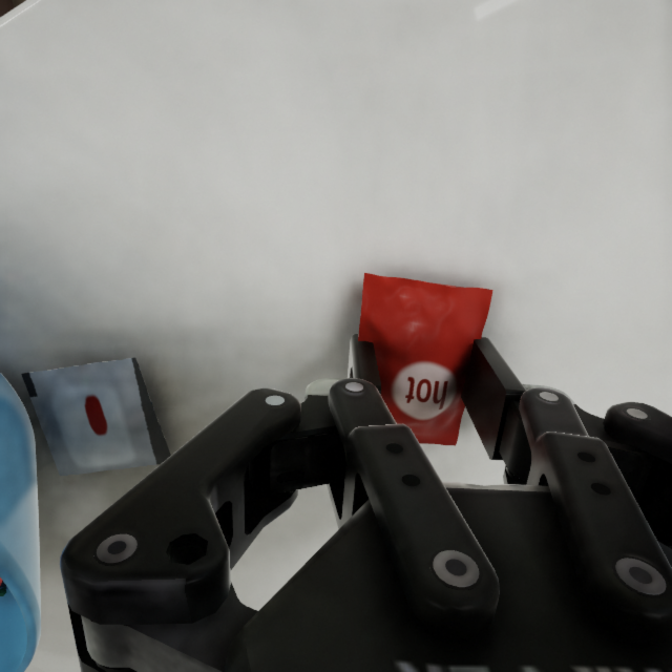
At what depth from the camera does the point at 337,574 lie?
0.247 feet

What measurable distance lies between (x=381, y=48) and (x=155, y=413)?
14.0 centimetres

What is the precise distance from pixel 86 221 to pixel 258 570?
0.182 meters

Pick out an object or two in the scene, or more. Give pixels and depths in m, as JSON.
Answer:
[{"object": "grey packet", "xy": [72, 410], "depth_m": 0.180}]

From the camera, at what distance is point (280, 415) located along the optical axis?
0.110m

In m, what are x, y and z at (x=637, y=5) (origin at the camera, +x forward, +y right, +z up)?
(0.116, 0.068, 0.074)

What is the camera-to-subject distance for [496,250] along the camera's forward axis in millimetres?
151

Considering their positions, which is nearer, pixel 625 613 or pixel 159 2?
pixel 625 613

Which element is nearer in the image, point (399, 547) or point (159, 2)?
point (399, 547)

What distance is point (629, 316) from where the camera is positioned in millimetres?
164

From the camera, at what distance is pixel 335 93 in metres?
0.126

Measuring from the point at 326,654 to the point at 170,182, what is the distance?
0.118 meters

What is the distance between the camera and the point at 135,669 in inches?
2.98

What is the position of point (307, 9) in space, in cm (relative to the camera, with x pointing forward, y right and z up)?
(11.6, -0.6, 7.3)

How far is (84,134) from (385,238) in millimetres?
84

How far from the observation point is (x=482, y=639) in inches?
2.62

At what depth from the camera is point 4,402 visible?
16.7 centimetres

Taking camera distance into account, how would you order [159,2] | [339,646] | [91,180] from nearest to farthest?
[339,646] → [159,2] → [91,180]
